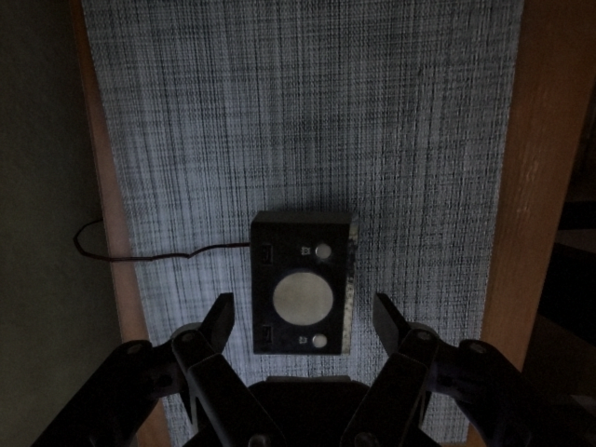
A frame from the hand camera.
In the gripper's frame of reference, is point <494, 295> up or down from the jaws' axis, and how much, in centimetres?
It's 3.6 centimetres down.

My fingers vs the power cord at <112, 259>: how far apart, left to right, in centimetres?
17.4 centimetres left, roughly.

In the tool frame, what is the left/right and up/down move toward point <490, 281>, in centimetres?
It's 18.1 centimetres right and 2.2 centimetres down in the gripper's frame.

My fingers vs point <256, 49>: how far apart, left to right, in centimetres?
3.6 centimetres left, roughly.

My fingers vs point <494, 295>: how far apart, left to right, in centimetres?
18.7 centimetres right, roughly.

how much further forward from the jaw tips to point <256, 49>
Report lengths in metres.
Roughly 0.066 metres.

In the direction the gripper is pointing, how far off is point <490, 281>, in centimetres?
About 6.7 centimetres.

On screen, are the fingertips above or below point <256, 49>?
In the 2D image, the fingertips are below point <256, 49>.

